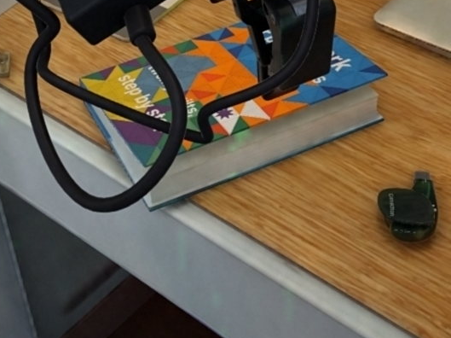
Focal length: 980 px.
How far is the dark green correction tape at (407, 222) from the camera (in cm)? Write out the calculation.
Physical size: about 4.6 cm
Edge pixels: (385, 221), (436, 198)
Size in the image = sqrt((436 - 385)^2 + (221 - 198)^2) = 56 px
Distance = focal length * physical size / size in the image = 980 * 4.6 / 56 = 80.5 cm
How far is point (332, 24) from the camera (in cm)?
43.8
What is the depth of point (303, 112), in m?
0.866
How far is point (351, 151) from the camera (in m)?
0.865
